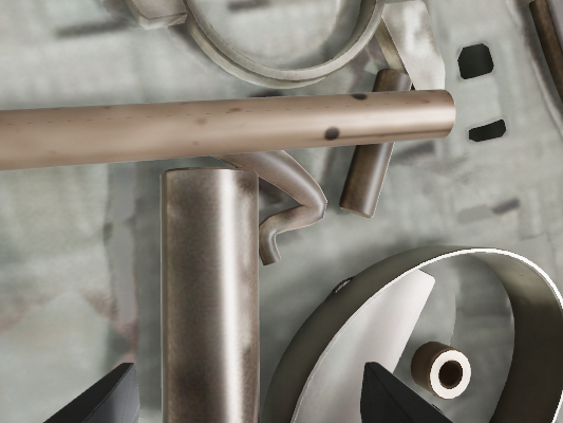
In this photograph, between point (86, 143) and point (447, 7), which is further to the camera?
point (447, 7)

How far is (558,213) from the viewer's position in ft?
0.82

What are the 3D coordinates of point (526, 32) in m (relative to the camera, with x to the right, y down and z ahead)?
(0.122, -0.089, 0.239)

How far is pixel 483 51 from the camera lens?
2.647 feet

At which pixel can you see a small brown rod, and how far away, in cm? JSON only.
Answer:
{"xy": [357, 195], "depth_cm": 19.8}

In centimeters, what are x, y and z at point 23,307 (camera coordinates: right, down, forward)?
(-9.8, 3.6, 17.8)

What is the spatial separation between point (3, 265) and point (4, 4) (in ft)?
0.32

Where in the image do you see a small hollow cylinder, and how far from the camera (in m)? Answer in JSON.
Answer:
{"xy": [437, 371], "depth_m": 0.208}

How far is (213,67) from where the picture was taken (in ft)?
0.63

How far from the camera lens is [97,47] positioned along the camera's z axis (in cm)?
18.0

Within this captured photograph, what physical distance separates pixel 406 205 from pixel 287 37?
92mm

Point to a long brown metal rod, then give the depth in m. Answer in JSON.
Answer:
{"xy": [214, 124], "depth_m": 0.162}

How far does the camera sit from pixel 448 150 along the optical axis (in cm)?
22.9

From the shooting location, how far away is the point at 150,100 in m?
0.19

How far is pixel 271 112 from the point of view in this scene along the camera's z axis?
16.7cm

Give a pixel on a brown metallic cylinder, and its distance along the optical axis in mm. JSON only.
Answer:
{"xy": [191, 302], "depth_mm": 165}

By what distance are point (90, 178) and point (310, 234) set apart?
0.307 feet

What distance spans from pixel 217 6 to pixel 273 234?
0.10m

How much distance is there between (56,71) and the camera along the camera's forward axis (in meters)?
0.18

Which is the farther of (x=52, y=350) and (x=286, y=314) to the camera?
(x=286, y=314)

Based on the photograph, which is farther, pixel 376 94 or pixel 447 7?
pixel 447 7
